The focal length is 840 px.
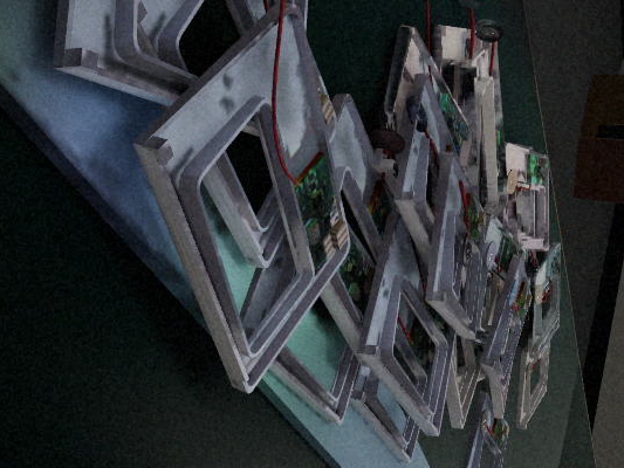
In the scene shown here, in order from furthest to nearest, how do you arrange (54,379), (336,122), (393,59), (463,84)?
(463,84) → (393,59) → (336,122) → (54,379)

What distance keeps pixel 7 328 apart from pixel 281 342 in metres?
0.096

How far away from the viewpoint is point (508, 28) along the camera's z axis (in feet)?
1.679

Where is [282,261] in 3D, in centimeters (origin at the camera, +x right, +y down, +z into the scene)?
(-1.0, 0.9, 27.4)

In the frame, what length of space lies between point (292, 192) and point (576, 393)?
82.5cm

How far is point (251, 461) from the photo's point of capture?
0.933 feet

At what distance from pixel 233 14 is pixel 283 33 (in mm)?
19

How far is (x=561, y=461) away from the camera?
924mm

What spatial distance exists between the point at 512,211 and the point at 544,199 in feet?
0.234

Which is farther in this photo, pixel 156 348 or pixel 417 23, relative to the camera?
pixel 417 23

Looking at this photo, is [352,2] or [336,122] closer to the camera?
[336,122]

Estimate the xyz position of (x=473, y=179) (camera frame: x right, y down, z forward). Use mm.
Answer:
(83, -28, 432)

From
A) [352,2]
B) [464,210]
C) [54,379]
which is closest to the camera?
[54,379]

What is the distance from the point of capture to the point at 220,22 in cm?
23.0

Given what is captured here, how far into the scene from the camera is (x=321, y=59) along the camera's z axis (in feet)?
0.944

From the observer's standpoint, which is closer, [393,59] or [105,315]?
[105,315]

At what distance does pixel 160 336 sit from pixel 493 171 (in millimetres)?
288

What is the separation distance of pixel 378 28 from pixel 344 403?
14.8cm

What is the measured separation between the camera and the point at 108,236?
0.671 ft

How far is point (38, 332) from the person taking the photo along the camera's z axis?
0.612 feet

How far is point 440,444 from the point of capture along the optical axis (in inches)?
18.79

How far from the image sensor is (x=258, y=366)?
0.250m

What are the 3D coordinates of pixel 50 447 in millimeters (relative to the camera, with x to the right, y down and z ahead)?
(-61, 50, 194)
